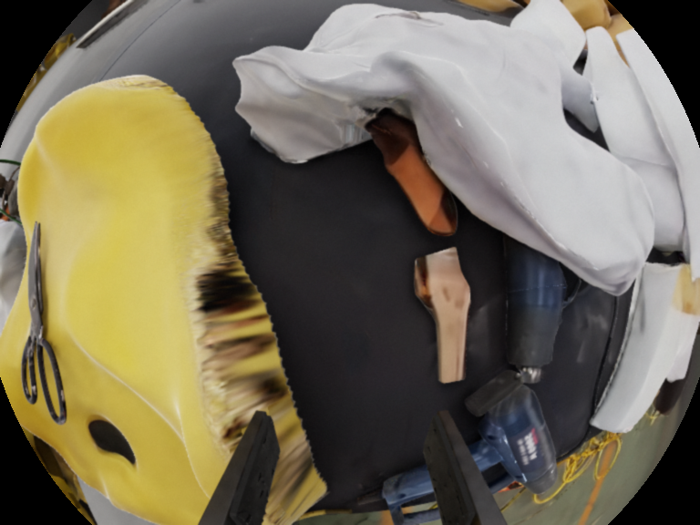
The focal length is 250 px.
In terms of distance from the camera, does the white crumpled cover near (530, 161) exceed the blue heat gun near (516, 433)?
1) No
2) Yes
2) Yes

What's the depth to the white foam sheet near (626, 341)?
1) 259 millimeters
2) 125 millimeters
1) 259 millimeters

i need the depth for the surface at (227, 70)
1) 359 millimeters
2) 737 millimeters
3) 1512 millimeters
1) 359 millimeters

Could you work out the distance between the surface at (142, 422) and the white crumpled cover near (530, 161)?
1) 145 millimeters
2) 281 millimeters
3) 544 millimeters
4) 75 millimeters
3) 544 millimeters

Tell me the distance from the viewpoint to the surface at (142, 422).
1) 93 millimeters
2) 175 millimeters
2) 175 millimeters

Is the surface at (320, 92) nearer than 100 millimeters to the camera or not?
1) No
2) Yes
1) No

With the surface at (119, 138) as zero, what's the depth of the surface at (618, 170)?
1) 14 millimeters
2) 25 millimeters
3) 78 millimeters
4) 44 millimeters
4) 44 millimeters

